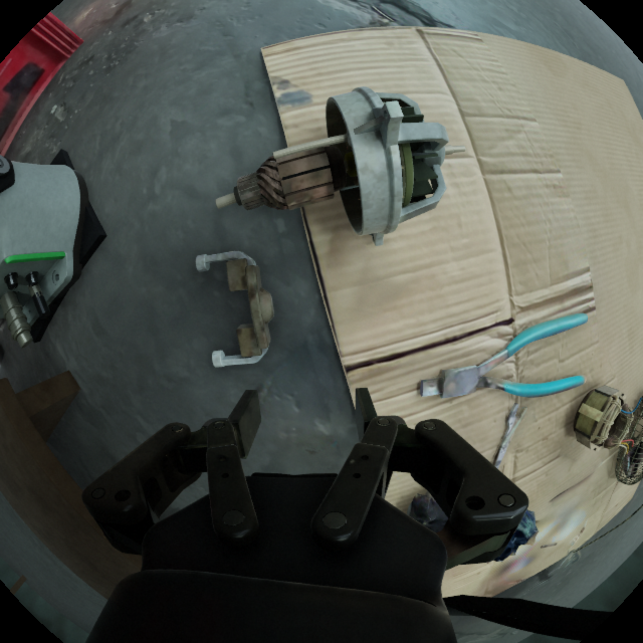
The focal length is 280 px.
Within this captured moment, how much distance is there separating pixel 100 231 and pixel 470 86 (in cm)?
42.9

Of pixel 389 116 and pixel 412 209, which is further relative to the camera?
pixel 412 209

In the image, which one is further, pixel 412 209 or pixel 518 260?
pixel 518 260

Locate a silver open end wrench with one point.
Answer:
[515, 421]

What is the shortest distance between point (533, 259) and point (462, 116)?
167mm

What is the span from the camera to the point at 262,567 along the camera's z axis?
48 mm

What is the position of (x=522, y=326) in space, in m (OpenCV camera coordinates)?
(0.211, 0.005, 0.245)

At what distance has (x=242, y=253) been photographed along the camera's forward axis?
0.728ft

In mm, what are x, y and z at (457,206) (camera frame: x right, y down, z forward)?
(126, -106, 227)

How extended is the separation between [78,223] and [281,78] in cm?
25.8

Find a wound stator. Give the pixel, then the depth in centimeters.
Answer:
(610, 420), 20.2 centimeters

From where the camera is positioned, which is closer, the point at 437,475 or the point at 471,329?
the point at 437,475

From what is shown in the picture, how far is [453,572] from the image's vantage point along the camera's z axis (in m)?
0.313

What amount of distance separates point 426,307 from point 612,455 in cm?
53.0

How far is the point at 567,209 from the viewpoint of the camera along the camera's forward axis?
8.85 inches

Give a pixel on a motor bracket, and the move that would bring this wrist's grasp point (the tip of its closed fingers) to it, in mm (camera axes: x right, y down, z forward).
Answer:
(243, 277), offset (-55, -82, 61)

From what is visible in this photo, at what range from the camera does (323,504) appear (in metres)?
0.063

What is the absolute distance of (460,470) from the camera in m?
0.076

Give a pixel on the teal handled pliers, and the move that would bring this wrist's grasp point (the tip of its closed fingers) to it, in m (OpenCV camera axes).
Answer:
(465, 379), offset (0.146, 0.009, 0.084)

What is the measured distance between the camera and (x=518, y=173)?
0.723 ft

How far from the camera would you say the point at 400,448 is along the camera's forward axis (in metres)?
0.103
